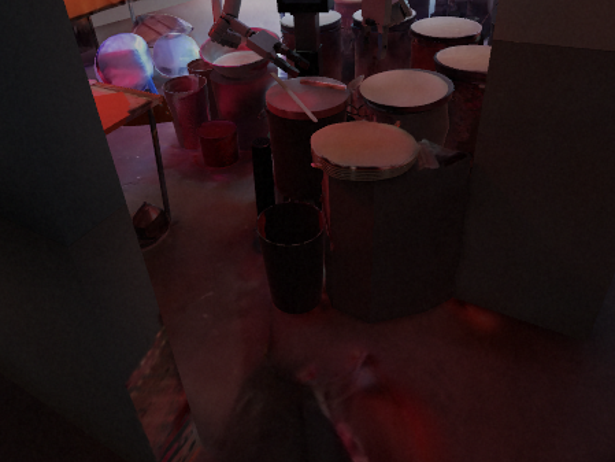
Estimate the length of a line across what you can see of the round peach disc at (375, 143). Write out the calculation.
Real size ≈ 37.5 cm
Edge pixels: (314, 143), (415, 143)
Size in pixels = 415 - 314 = 101 px
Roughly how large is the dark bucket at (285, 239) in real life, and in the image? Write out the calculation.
Real size ≈ 50.4 cm
Edge pixels: (290, 201), (290, 313)
Size in pixels = 313 - 201 = 112 px
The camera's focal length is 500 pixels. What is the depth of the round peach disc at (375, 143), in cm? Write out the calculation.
Depth = focal length · real size / size in pixels = 500 · 37.5 / 101 = 185.6 cm
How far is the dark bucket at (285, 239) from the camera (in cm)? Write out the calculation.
Depth = focal length · real size / size in pixels = 500 · 50.4 / 112 = 225.0 cm
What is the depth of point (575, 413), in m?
1.796
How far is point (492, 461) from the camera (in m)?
1.679
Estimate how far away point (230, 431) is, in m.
1.844
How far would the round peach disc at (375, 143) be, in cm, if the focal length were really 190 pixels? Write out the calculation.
Depth = focal length · real size / size in pixels = 190 · 37.5 / 101 = 70.5 cm
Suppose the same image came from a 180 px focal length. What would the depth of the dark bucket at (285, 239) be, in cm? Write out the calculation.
Depth = focal length · real size / size in pixels = 180 · 50.4 / 112 = 81.0 cm
